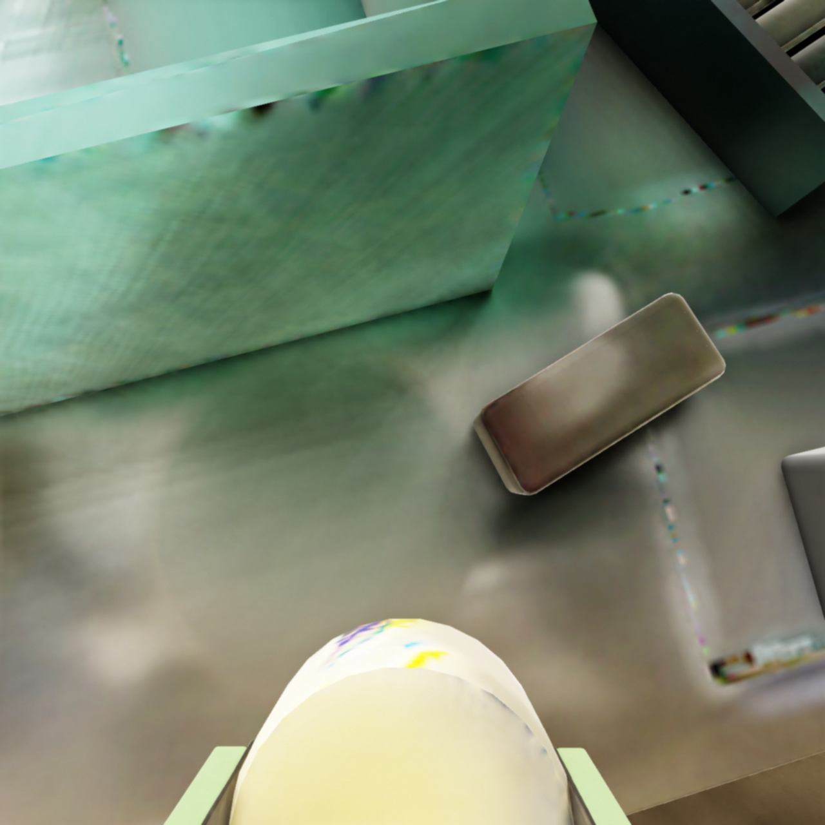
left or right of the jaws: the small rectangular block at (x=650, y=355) Right
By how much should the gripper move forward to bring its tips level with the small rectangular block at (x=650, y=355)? About 4.5 cm
